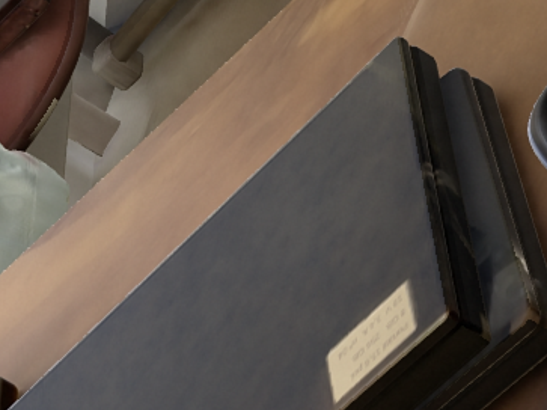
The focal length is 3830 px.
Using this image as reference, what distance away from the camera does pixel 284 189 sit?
6.361ft

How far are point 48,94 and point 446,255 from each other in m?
1.519

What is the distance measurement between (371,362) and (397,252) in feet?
0.202

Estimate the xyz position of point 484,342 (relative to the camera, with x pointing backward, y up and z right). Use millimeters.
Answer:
(-1752, -63, 97)

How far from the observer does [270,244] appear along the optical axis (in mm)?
1920

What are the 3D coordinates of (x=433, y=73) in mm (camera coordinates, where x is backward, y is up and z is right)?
(-1915, 66, 80)

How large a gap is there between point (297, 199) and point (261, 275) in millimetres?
43

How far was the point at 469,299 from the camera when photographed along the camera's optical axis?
5.789 feet

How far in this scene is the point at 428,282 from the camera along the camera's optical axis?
177.1 cm

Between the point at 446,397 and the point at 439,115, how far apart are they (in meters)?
0.177

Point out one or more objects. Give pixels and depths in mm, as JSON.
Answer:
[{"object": "black rectangular slab", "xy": [540, 320], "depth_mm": 1745}]

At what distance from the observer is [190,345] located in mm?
1936

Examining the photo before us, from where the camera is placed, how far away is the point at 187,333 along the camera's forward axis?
1.946 m

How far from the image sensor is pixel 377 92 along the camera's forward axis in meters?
1.908

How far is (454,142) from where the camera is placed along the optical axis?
1874 mm
